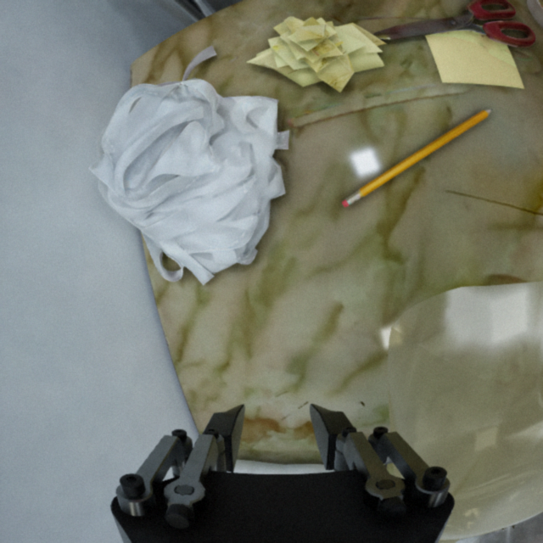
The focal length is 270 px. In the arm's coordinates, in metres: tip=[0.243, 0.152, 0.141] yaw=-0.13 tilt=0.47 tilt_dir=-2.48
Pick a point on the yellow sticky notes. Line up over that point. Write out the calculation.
Yellow sticky notes: at (265, 61)
Going straight down, the gripper lands at: (314, 335)
Error right in the image ≈ -0.046 m
Error up in the image ≈ 0.285 m
Image right, in the arm's axes = (cos(yaw), sin(yaw)) = (cos(-0.13), sin(-0.13)) = (0.992, -0.130)
Image up, in the arm's axes = (-sin(yaw), cos(yaw)) = (0.130, 0.992)
Move = error right × image right + error up × image up = -0.046 × (0.992, -0.130) + 0.285 × (0.130, 0.992) = (-0.009, 0.289) m
Target = tip + move = (0.243, 0.152) + (-0.009, 0.289) = (0.234, 0.441) m
Length of the move = √((-0.009)² + 0.289²) = 0.289 m
Lined up before the move (within 0.02 m)? 0.289 ≥ 0.02, so no
